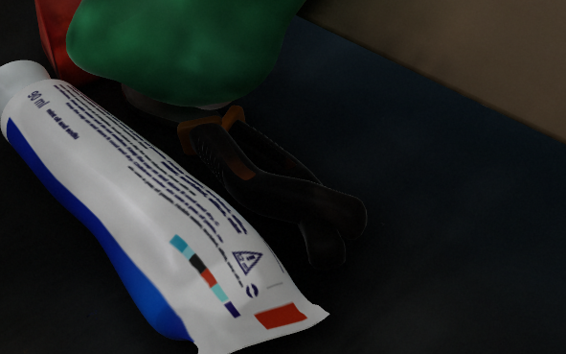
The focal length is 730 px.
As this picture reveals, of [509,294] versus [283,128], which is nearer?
[509,294]

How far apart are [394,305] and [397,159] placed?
2.98 inches

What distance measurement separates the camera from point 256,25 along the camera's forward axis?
280 millimetres

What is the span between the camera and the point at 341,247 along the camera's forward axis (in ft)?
0.786

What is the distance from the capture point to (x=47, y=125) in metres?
0.267

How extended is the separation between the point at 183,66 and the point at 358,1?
75 mm

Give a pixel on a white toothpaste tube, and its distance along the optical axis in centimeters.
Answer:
[147, 211], 23.7 centimeters

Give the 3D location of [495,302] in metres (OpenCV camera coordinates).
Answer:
(0.071, 0.042, 0.241)

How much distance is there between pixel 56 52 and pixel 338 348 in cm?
18.9

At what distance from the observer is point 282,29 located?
0.293 metres

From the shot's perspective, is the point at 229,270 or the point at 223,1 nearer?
the point at 229,270

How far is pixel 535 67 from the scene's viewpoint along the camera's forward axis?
24.6 cm

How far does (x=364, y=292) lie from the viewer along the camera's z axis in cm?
24.5

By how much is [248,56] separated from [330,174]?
57 millimetres

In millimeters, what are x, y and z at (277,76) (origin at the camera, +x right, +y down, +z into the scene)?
(-3, -48, 345)

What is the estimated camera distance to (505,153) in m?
0.299

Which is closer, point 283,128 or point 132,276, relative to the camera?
point 132,276

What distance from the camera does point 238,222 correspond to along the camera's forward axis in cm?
23.5
